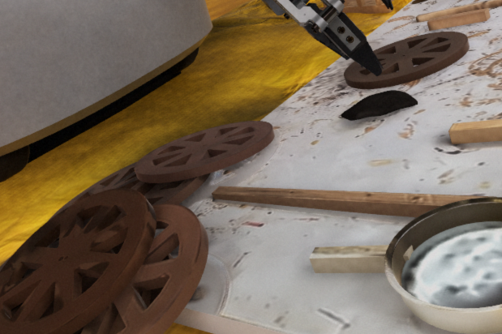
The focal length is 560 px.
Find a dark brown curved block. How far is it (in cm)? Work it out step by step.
Pixel: (404, 99)
Edge pixels: (341, 113), (411, 96)
Size in pixels = √((411 - 341)² + (113 - 96)²) = 72 px
Real size ≈ 6.3 cm
Distance from the camera = focal length × real size / size in pixels = 560 × 6.3 / 72 = 49.0 cm
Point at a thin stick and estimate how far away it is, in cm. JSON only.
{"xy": [395, 207], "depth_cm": 32.9}
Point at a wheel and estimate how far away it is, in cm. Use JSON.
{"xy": [140, 323], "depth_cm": 29.3}
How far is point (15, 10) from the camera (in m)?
0.611
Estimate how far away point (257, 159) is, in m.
0.485
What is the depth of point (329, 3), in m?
0.394
